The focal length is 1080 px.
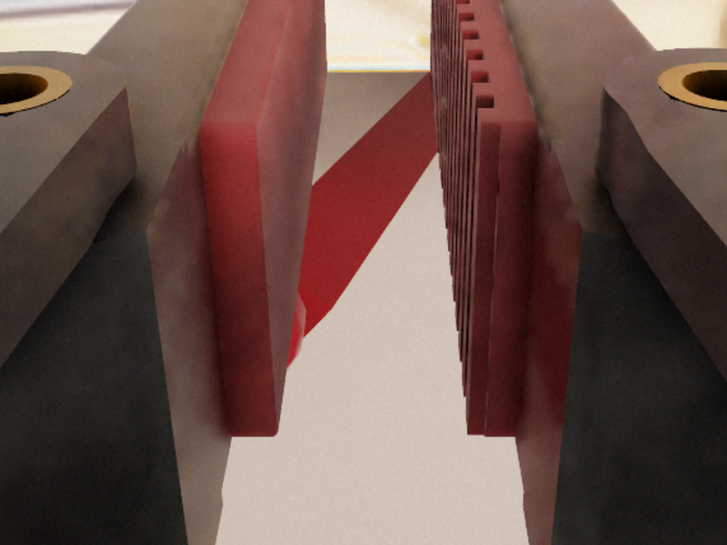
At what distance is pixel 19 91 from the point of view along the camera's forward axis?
1.91 inches

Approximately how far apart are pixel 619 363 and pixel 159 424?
0.069 ft

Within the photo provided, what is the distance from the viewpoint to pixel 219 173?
59 mm

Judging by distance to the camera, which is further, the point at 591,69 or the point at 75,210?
the point at 591,69

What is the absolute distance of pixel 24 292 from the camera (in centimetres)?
3.7

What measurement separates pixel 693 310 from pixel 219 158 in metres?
0.03

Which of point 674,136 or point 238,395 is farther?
point 238,395

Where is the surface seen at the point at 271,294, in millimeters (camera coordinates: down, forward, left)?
(1, 65, 6)

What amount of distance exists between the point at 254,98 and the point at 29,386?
0.072ft

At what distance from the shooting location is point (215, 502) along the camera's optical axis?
0.204 ft

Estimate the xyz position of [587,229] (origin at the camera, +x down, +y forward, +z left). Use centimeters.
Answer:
(-0.2, 4.5, -0.9)

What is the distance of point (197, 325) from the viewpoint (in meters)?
0.06

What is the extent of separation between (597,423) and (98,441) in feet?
0.07

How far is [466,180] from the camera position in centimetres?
6.9

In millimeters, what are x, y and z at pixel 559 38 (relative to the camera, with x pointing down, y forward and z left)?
(-15, 67, -12)

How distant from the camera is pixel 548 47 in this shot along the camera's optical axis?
0.07 meters

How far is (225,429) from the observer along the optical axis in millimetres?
66

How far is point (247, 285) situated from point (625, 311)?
25 mm

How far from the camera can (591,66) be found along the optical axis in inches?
2.47
